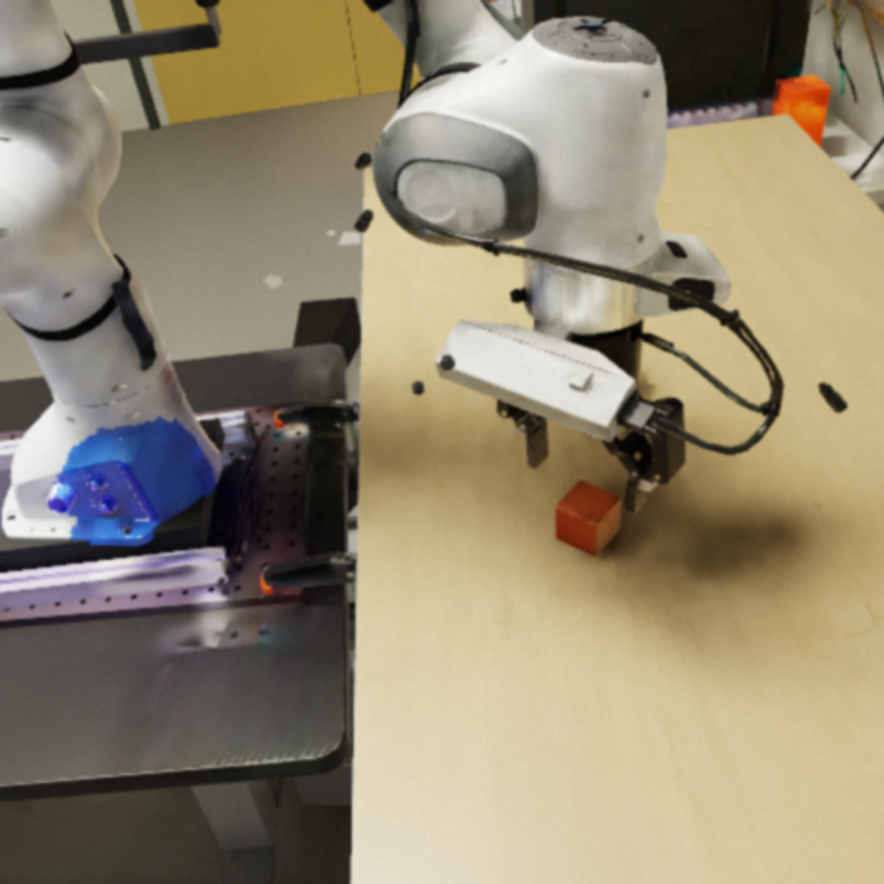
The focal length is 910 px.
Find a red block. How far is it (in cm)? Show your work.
Location: (590, 525)
Endpoints: (572, 546), (602, 488)
Size in pixels = √((602 − 572)² + (546 − 488)²) = 65 px
True size ≈ 5.4 cm
Distance = focal length × true size / size in pixels = 910 × 5.4 / 65 = 75.6 cm
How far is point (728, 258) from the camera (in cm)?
108.0
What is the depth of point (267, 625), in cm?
84.9
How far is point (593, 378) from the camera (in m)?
0.550
